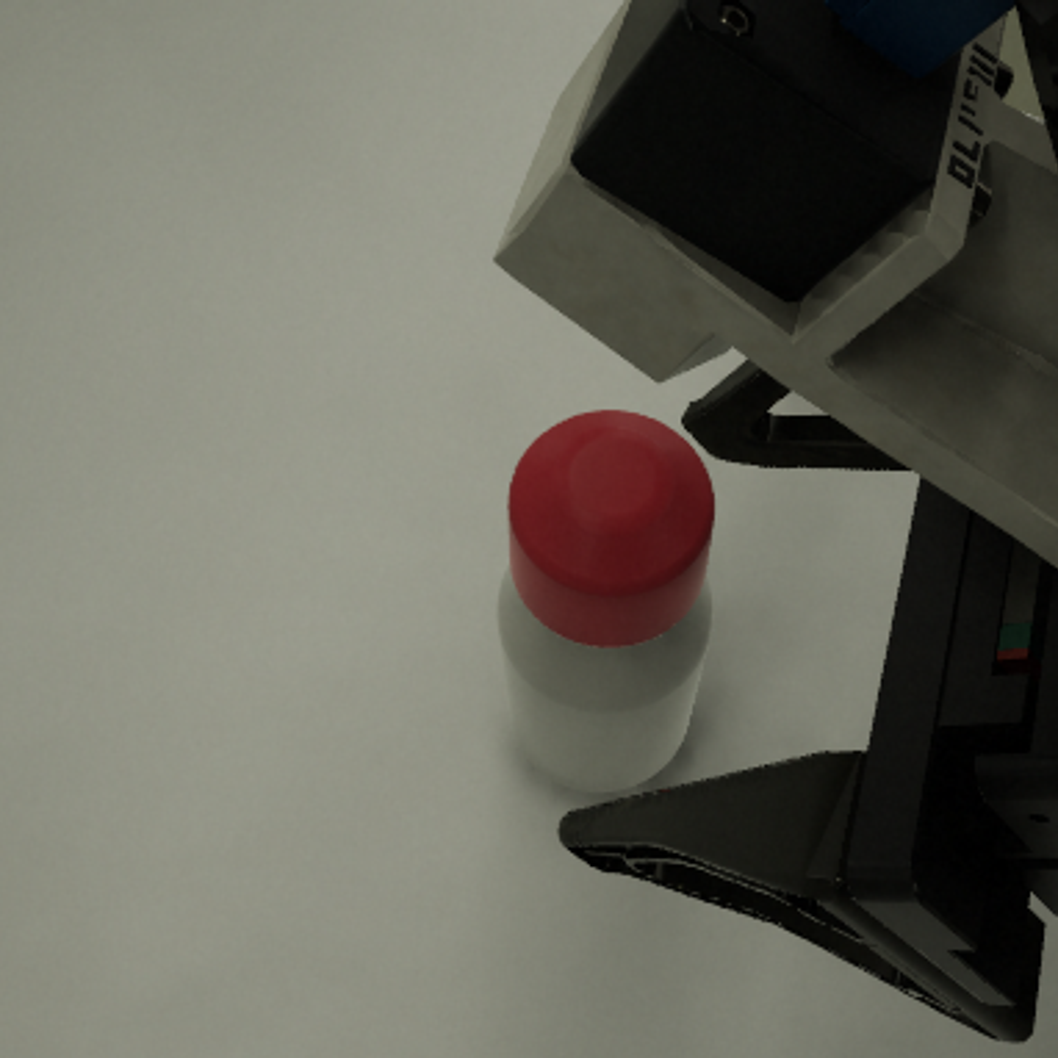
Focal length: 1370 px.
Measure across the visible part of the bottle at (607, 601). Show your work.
Real span ≈ 5.7 cm
Edge pixels: (496, 601), (711, 601)
Span in the image = 711 − 496 = 215 px
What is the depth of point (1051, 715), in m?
0.161
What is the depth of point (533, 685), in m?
0.367
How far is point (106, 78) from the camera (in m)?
0.538
